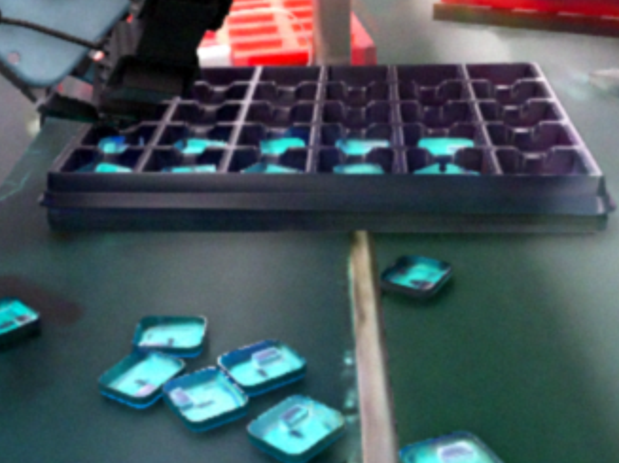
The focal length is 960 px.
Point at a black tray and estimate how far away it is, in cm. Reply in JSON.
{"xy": [428, 99], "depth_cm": 91.8}
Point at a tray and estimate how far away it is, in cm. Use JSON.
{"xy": [576, 21], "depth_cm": 118.1}
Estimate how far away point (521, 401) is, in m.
0.525
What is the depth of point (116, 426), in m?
0.532
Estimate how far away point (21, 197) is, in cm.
85.0
